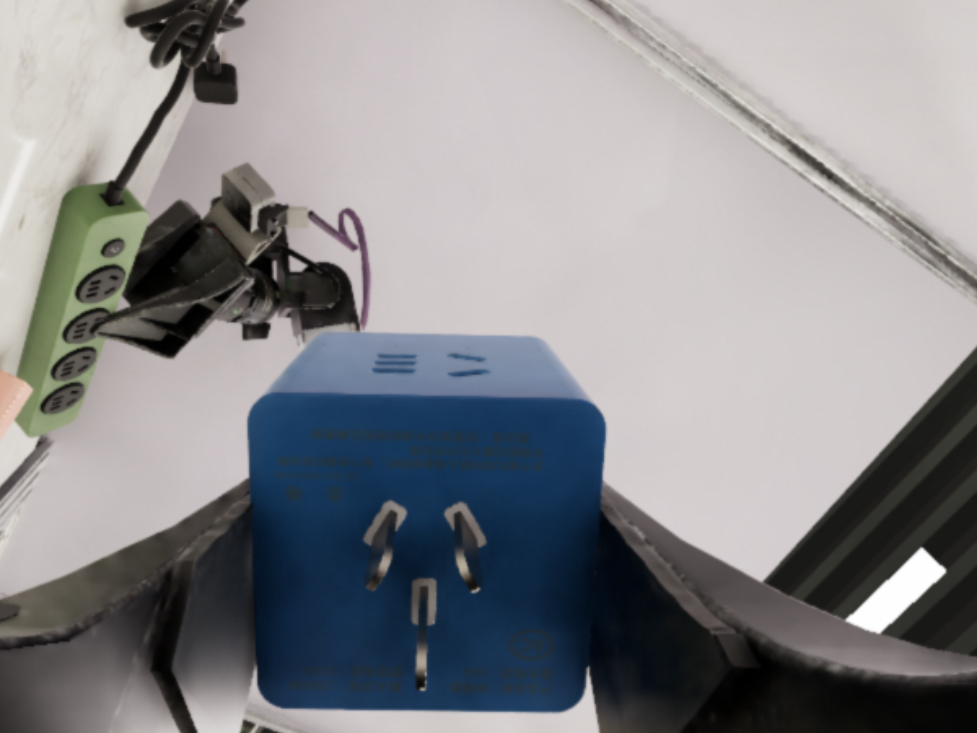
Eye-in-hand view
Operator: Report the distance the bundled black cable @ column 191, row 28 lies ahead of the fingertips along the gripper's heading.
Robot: ~38.0 cm
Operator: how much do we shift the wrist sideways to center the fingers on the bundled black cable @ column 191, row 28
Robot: 15.8 cm left
